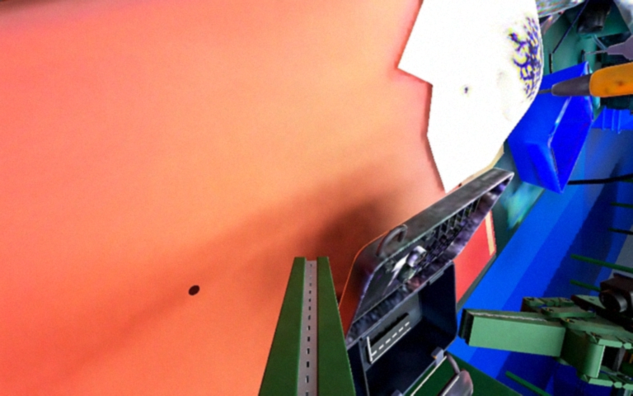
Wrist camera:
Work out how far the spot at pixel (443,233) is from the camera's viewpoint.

It's roughly 189 millimetres from the lens.

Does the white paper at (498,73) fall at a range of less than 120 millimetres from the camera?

No

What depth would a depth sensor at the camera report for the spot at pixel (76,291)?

The camera is 120 millimetres from the spot at pixel (76,291).

